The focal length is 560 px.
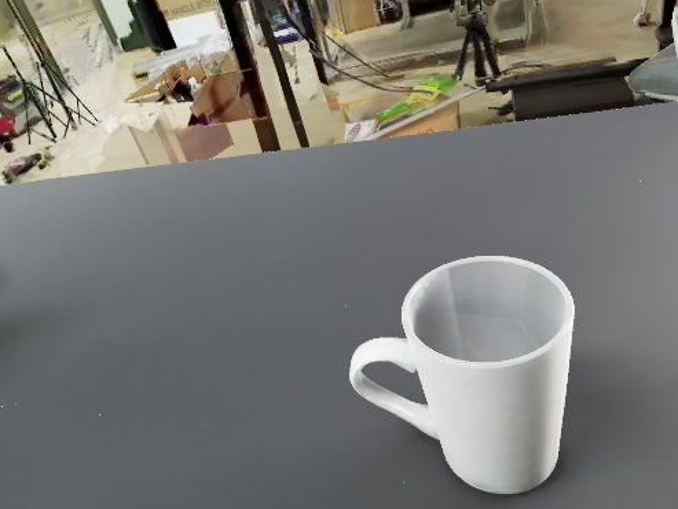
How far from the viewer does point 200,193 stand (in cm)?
77.4

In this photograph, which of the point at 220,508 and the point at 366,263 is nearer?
the point at 220,508

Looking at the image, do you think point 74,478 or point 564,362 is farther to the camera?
point 74,478

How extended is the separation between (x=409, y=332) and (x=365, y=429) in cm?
13.9

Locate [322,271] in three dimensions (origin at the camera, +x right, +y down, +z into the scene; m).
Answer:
(-0.018, 0.018, 0.564)

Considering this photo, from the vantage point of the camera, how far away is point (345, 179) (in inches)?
27.73

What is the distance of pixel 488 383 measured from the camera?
274 mm

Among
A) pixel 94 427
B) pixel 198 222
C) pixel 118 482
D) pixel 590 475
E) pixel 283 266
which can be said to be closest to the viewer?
pixel 590 475

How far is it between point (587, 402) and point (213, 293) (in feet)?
1.173

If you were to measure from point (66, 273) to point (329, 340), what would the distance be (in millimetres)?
400

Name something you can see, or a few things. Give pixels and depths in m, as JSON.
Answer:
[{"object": "white mug", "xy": [462, 343], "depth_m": 0.363}]

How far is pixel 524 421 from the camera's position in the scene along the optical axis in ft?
0.968

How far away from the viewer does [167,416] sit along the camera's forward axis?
1.486ft

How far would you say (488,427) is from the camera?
298mm

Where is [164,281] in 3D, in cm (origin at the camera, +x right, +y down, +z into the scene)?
(-19.9, 3.1, 61.7)

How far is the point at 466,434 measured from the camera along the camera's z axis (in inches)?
12.23

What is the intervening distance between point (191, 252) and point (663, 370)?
1.566ft

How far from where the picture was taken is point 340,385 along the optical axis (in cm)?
44.0
